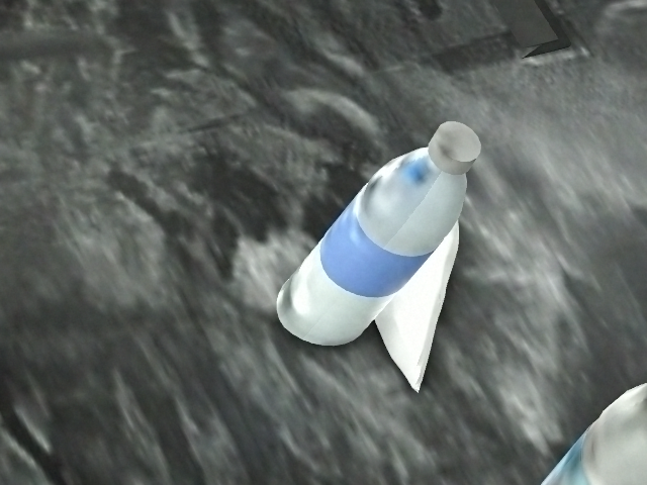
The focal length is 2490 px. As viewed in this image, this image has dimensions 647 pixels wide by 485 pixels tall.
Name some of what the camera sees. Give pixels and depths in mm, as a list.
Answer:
- small water bottle [381,225]: 1530 mm

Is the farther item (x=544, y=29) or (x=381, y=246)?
(x=544, y=29)

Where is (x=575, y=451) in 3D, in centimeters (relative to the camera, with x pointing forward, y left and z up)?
(146.8, -14.9, -12.3)

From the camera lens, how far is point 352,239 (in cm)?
155.5

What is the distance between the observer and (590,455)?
1.45m

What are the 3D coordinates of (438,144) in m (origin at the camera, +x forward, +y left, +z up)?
(1.491, -0.069, 0.059)

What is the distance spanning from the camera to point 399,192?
4.975 ft

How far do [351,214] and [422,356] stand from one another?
0.433ft

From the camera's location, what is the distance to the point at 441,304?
1.67 m

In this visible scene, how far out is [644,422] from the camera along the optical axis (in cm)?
141.4

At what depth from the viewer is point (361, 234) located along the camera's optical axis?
154.6 cm

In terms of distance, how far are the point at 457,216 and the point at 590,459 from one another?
0.18m

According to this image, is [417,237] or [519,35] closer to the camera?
[417,237]

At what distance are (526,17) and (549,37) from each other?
0.02 metres

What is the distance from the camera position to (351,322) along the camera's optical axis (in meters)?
1.62

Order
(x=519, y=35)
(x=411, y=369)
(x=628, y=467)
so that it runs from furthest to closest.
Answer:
(x=519, y=35) → (x=411, y=369) → (x=628, y=467)

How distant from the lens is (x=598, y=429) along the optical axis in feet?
4.74
